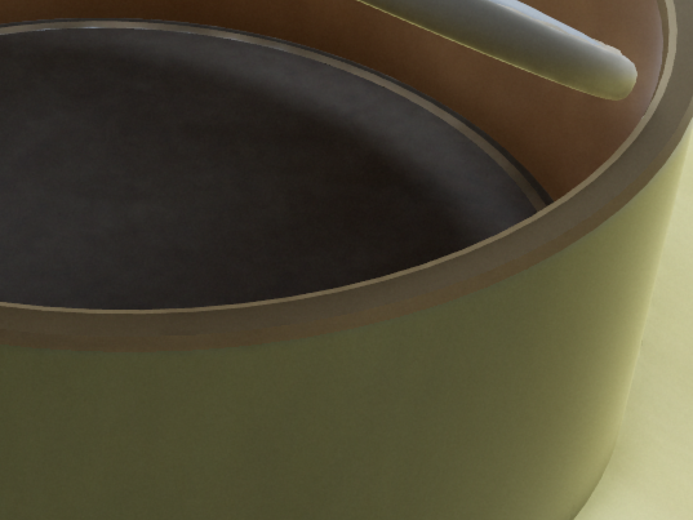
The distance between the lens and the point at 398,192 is 28 cm.
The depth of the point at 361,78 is 30 cm.
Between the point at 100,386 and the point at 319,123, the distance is 10 cm.
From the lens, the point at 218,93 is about 29 cm away.
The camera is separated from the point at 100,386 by 20 cm.
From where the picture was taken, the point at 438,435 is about 21 cm away.
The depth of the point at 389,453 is 21 cm.
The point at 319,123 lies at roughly 29 cm from the camera.
